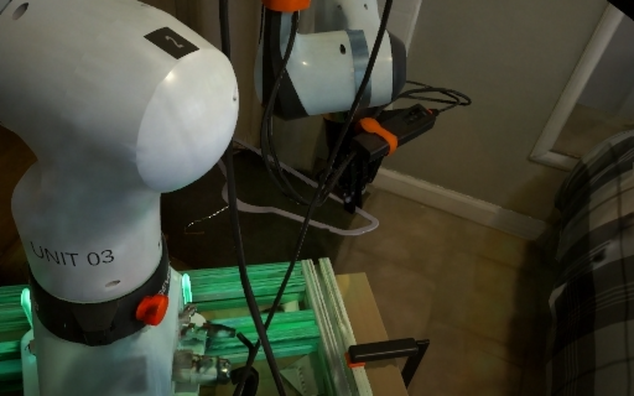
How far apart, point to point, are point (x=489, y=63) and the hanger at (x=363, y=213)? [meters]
0.92 m

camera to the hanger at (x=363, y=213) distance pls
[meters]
0.90 m

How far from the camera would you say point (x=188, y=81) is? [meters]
0.30 m

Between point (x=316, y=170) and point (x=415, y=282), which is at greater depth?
point (x=316, y=170)

